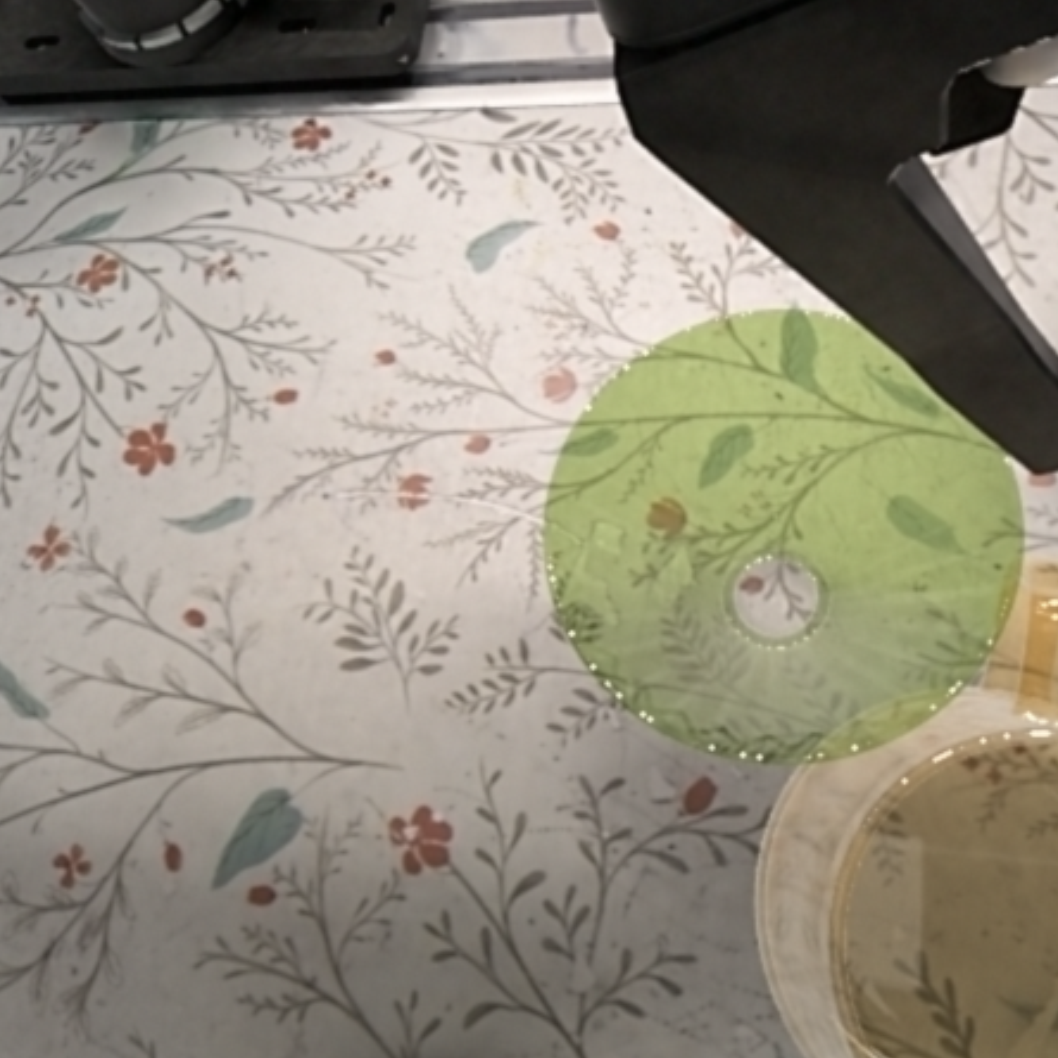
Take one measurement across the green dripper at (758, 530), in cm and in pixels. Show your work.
Actual size ≈ 9.6 cm
Endpoints: (601, 388), (950, 703)
Size in the image = √((950 − 601)² + (703 − 388)²) = 470 px
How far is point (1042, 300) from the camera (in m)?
0.272
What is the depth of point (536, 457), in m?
0.286
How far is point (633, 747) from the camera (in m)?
0.255
